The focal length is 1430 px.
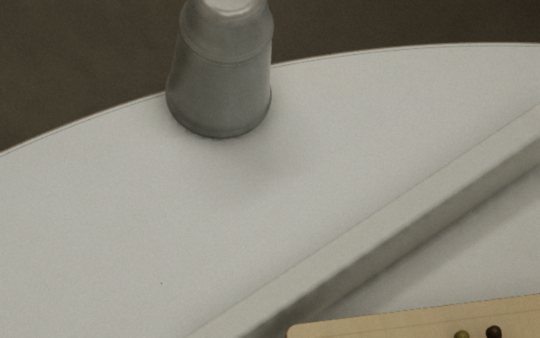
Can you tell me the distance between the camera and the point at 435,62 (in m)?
0.632

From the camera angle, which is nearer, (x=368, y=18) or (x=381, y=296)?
(x=381, y=296)

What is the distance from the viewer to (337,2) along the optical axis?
158.6 cm

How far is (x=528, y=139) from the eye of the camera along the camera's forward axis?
57.7 centimetres

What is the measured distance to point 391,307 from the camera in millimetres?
560

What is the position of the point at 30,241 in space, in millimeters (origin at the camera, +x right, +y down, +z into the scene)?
(-95, 29, 566)

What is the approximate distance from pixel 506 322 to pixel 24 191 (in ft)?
0.653

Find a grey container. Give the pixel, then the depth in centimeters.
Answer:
[211,89], 57.4 centimeters

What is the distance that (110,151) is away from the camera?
1.942 ft

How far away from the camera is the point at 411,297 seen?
0.563 meters

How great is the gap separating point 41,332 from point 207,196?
8.9 centimetres

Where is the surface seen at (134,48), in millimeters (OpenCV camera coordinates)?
(-145, -129, 1527)

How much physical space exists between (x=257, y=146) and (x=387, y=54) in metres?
0.077

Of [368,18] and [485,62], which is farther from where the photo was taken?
[368,18]

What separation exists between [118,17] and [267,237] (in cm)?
100.1

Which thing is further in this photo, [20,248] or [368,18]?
[368,18]

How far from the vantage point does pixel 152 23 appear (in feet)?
5.075

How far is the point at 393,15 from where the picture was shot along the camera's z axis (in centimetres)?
158.4
